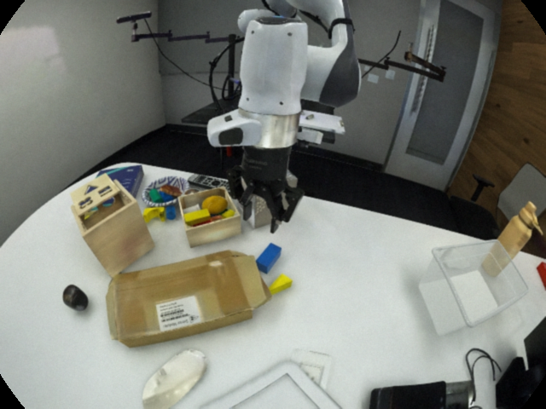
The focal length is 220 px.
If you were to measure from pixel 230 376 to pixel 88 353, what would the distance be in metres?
0.29

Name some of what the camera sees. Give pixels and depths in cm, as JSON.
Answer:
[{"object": "wooden shape sorter cube", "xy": [108, 239], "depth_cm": 36.3}, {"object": "brown cardboard box", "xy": [218, 296], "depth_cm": 35.5}, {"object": "blue block", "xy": [270, 253], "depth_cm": 47.0}, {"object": "clear plastic container", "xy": [464, 301], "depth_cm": 38.9}]

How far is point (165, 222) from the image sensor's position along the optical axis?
0.55 meters

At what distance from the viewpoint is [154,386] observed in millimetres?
243

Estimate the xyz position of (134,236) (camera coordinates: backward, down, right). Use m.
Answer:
(-0.420, 0.071, -0.306)

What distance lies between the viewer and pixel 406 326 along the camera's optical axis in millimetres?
360

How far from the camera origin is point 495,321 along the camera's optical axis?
322 mm

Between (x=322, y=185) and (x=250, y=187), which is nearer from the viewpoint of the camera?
(x=250, y=187)

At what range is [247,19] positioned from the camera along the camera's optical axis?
1.934 feet

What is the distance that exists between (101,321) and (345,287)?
0.53m

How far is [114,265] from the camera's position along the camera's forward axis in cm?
39.3

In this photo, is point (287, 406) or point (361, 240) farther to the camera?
point (361, 240)

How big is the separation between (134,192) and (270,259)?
1.600ft

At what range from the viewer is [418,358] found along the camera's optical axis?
30.0 centimetres

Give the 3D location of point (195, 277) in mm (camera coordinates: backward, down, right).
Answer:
(-375, 134, -142)

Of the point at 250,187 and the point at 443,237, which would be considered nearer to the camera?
the point at 250,187

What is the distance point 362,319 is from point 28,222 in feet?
3.62

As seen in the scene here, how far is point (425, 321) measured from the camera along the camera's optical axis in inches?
14.33
